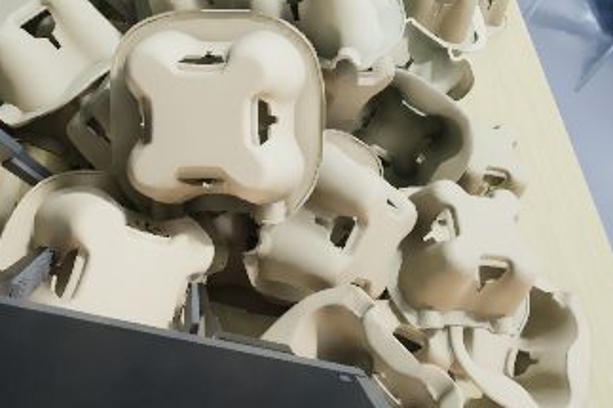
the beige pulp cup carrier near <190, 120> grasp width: 10.9 centimeters
